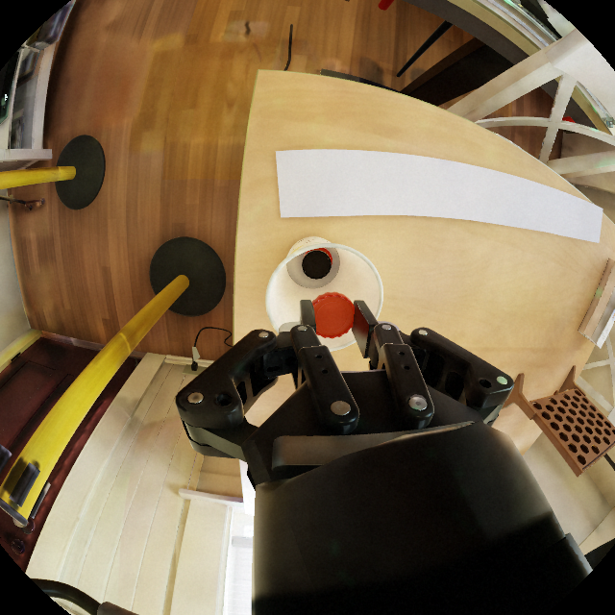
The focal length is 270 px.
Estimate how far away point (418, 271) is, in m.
0.310
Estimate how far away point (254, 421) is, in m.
0.397
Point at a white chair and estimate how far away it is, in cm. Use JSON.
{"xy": [476, 102], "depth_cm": 29.9}
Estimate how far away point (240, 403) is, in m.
0.081
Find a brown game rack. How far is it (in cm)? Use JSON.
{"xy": [565, 413], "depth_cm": 33.8}
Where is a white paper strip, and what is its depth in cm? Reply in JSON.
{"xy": [472, 189], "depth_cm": 26.6}
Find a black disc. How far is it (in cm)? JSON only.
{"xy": [312, 262], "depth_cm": 27.8}
